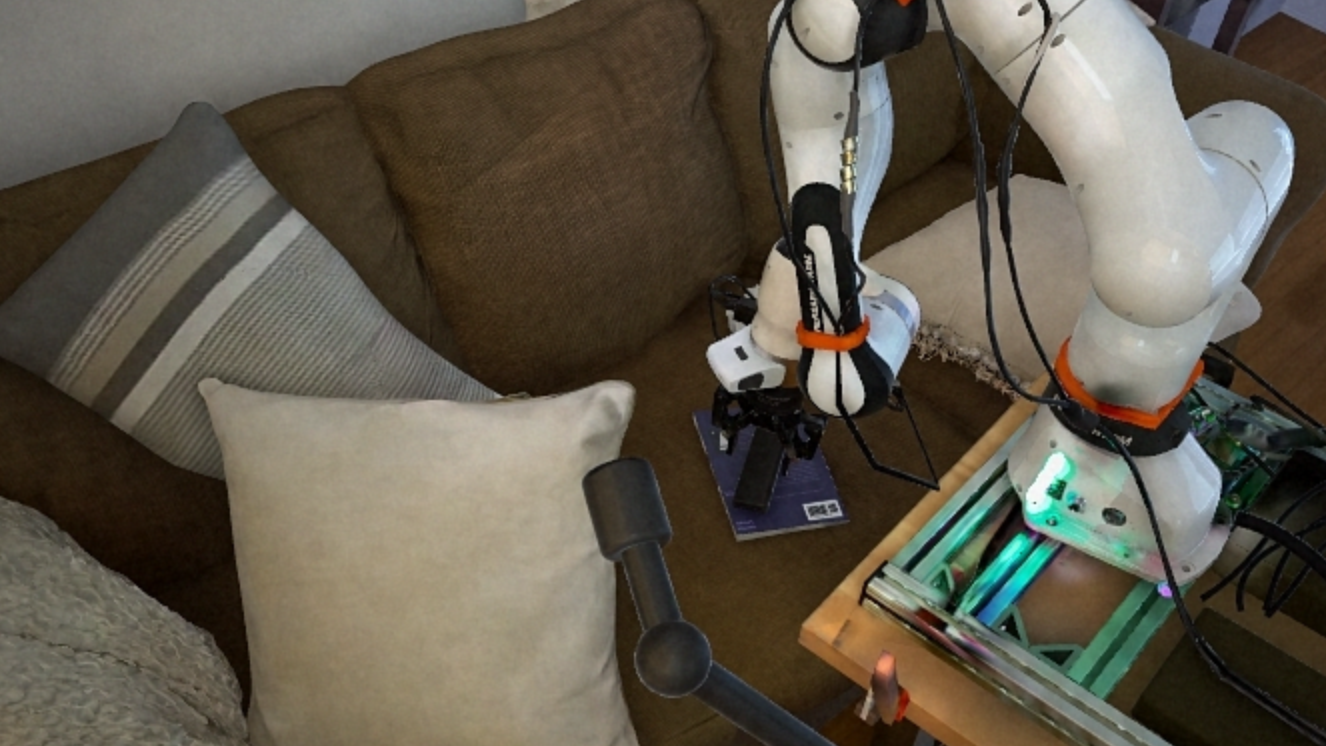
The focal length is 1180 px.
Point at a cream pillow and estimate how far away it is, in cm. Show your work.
Position in the image: (445, 561)
Edge pixels: (242, 594), (615, 576)
Size in the image = sqrt((615 - 242)^2 + (594 - 576)^2) = 373 px
Real size: about 38.4 cm
Depth = focal length * real size / size in the image = 1180 * 38.4 / 373 = 121.5 cm
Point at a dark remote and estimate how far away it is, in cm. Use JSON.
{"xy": [763, 461], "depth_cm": 157.5}
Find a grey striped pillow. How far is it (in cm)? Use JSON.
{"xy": [297, 335], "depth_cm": 128.4}
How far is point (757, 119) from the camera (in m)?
1.811
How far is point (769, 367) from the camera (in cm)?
132.8
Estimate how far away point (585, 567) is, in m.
1.233
